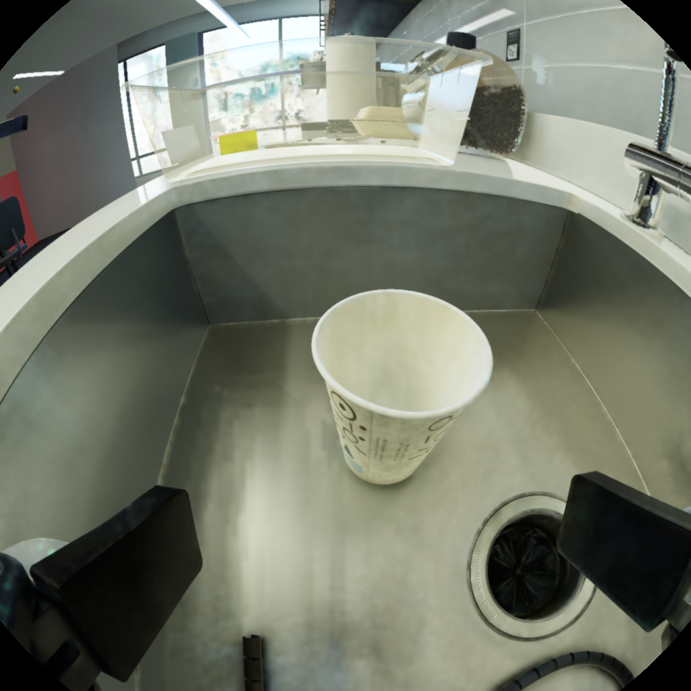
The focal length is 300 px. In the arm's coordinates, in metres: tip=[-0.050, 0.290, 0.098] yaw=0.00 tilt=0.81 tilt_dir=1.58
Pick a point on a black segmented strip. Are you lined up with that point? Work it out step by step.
Black segmented strip: pixel (252, 672)
Spot straight below the gripper: (362, 568)
Offset right in the image ≈ -0.062 m
Offset up in the image ≈ -0.075 m
Image right, in the arm's axes = (cos(yaw), sin(yaw)) = (cos(0.00), sin(0.00)) = (1.000, 0.000)
Image up, in the arm's axes = (-sin(yaw), cos(yaw)) = (0.000, 1.000)
Move = offset right × image right + offset up × image up = -0.062 × (1.000, 0.000) + (-0.075) × (0.000, 1.000) = (-0.062, -0.075) m
New position = tip + move = (-0.050, 0.290) + (-0.062, -0.075) = (-0.112, 0.215) m
Distance to move = √((-0.062)² + (-0.075)²) = 0.097 m
Lined up (within 0.02 m)? 0.097 ≥ 0.02, so no
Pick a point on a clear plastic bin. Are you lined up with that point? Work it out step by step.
Clear plastic bin: pixel (257, 125)
Spot straight below the gripper: (362, 568)
Offset right in the image ≈ -0.085 m
Offset up in the image ≈ 0.259 m
Image right, in the arm's axes = (cos(yaw), sin(yaw)) = (cos(0.00), sin(0.00)) = (1.000, 0.000)
Image up, in the arm's axes = (-sin(yaw), cos(yaw)) = (0.000, 1.000)
Move = offset right × image right + offset up × image up = -0.085 × (1.000, 0.000) + 0.259 × (0.000, 1.000) = (-0.085, 0.259) m
New position = tip + move = (-0.050, 0.290) + (-0.085, 0.259) = (-0.135, 0.549) m
Distance to move = √((-0.085)² + 0.259²) = 0.273 m
Lined up (within 0.02 m)? 0.273 ≥ 0.02, so no
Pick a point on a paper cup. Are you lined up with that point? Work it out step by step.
Paper cup: pixel (424, 353)
Spot straight below the gripper: (362, 568)
Offset right in the image ≈ 0.041 m
Offset up in the image ≈ 0.117 m
Image right, in the arm's axes = (cos(yaw), sin(yaw)) = (cos(0.00), sin(0.00)) = (1.000, 0.000)
Image up, in the arm's axes = (-sin(yaw), cos(yaw)) = (0.000, 1.000)
Move = offset right × image right + offset up × image up = 0.041 × (1.000, 0.000) + 0.117 × (0.000, 1.000) = (0.041, 0.117) m
New position = tip + move = (-0.050, 0.290) + (0.041, 0.117) = (-0.009, 0.407) m
Distance to move = √(0.041² + 0.117²) = 0.124 m
Lined up (within 0.02 m)? 0.124 ≥ 0.02, so no
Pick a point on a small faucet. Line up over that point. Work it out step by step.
Small faucet: pixel (648, 222)
Spot straight below the gripper: (362, 568)
Offset right in the image ≈ 0.278 m
Offset up in the image ≈ 0.182 m
Image right, in the arm's axes = (cos(yaw), sin(yaw)) = (cos(0.00), sin(0.00)) = (1.000, 0.000)
Image up, in the arm's axes = (-sin(yaw), cos(yaw)) = (0.000, 1.000)
Move = offset right × image right + offset up × image up = 0.278 × (1.000, 0.000) + 0.182 × (0.000, 1.000) = (0.278, 0.182) m
New position = tip + move = (-0.050, 0.290) + (0.278, 0.182) = (0.228, 0.472) m
Distance to move = √(0.278² + 0.182²) = 0.332 m
Lined up to begin with (within 0.02 m)? 0.332 ≥ 0.02, so no
